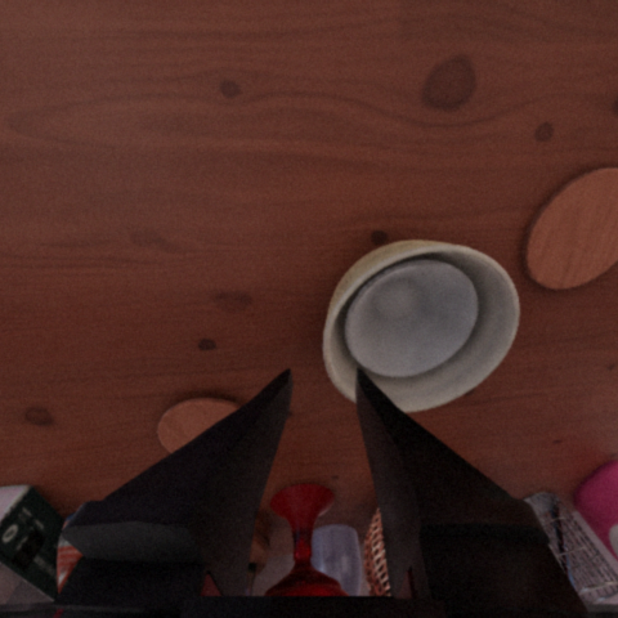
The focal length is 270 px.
Input: On which side, left or right, of the fingers is the wooden coaster at 568,223?
Output: Right.
Input: Say whether I should move up or down, in my camera's view, to point at the point at 613,429.
Output: Down.
Input: how far from the white bowl at 433,314 are the gripper tips right now
I need it in centimetres. A rough figure will do.
Output: 11 centimetres.
Input: Does the TCP fall short of the point at 376,17 after 6 centimetres along its heading?
Output: Yes.
